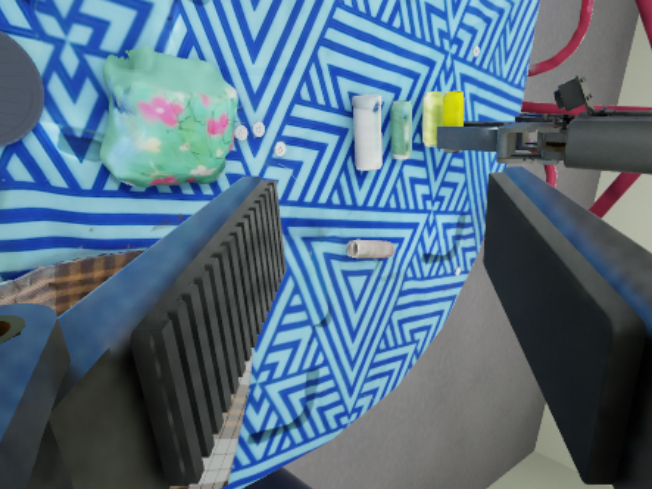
The gripper tips — how far from the green flowered pincushion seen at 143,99 (cm)? Digits only.
26.8

Work out how far the gripper fingertips are from the yellow thread spool seen at 452,105. [cm] Digits only.
43.6

To line the hand up with the pinkish-beige thread spool seen at 377,249, how far left or right, and how far up or down (cm)? Digits only. Positive means right and up.
(-0.2, -16.3)

how far is the green thread spool seen at 404,117 in front of gripper along the direction its pointing
[cm] Digits only.
43.7

In the end effector's frame, what displacement reaches point 311,305 (cm)? Digits only. Use signs: + is right and up and forward.
(-6.7, -20.4, 35.4)

